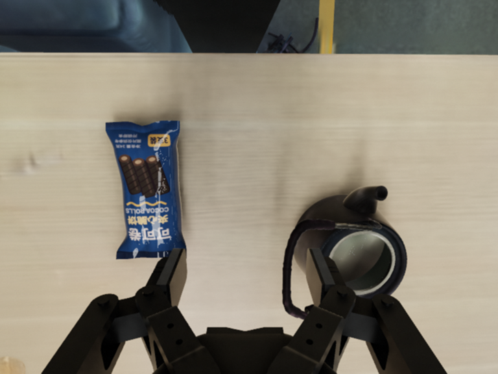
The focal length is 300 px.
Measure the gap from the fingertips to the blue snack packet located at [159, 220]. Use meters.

approx 0.100 m

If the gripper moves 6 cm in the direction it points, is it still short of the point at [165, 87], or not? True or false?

true

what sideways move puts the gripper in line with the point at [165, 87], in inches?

2.7 in to the left to line up with the point at [165, 87].

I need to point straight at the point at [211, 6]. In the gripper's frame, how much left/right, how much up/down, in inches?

Aligning the claw with the point at [211, 6] in the gripper's frame takes 1.8 in to the left and 7.7 in up.

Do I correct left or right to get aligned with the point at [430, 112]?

right

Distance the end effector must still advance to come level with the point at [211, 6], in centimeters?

28.3 cm or so.

